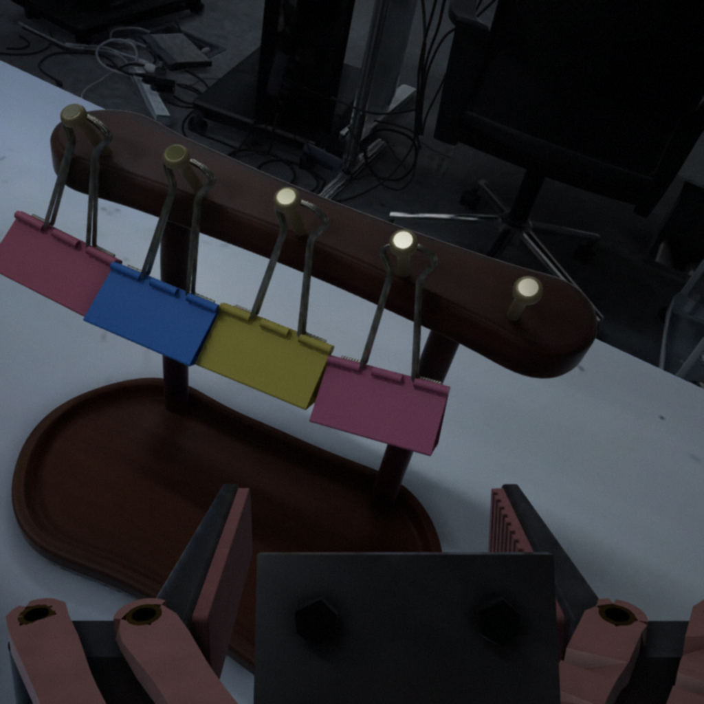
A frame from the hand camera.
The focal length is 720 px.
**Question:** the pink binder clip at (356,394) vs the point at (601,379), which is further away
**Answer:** point at (601,379)

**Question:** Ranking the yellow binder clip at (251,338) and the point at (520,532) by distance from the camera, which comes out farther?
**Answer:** yellow binder clip at (251,338)

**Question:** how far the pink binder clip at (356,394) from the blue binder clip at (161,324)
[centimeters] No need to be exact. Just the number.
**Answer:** 9

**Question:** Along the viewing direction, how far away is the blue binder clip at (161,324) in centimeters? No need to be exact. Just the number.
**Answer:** 30

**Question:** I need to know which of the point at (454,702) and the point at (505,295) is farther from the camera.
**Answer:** point at (505,295)

